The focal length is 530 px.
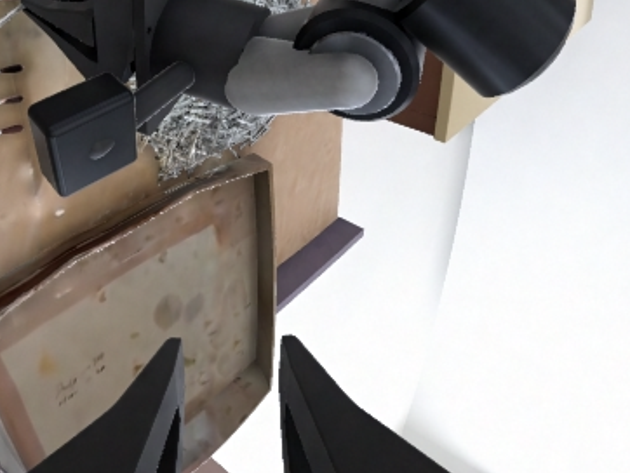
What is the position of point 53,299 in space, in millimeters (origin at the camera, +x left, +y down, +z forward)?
(234, 60, 438)

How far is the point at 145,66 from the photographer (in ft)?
0.796

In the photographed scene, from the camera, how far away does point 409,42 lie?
0.685 feet

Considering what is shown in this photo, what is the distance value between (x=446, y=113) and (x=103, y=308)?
0.843 metres

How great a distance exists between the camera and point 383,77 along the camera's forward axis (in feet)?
0.714

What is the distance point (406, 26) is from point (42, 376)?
436 mm

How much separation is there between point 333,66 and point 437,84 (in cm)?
93.9

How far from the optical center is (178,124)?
18.74 inches

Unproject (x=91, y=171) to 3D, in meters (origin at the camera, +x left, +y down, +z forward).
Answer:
(0.094, -0.028, 0.211)

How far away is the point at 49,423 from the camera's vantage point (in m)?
0.459

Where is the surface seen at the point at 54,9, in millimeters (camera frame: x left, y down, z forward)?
(133, -121, 239)

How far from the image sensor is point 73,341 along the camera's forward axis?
1.524 ft

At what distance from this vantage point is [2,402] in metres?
0.415

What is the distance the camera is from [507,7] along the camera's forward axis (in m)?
0.179

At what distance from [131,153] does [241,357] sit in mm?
472

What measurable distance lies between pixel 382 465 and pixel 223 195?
0.527 meters

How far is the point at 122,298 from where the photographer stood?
49.9 cm
